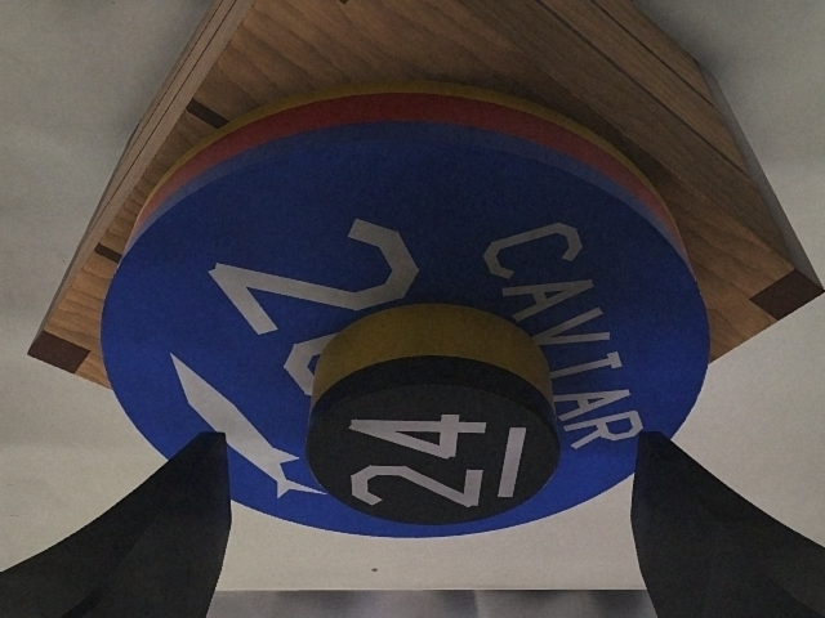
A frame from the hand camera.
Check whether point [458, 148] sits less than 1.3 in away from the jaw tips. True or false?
False.
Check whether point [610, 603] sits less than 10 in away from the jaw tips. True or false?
False.
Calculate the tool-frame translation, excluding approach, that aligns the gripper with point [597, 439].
Right 1.6 in and down 0.4 in.
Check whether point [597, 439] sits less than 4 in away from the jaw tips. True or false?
True.
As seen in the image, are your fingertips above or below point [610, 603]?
Above.
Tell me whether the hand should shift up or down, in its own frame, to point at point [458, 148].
Up.
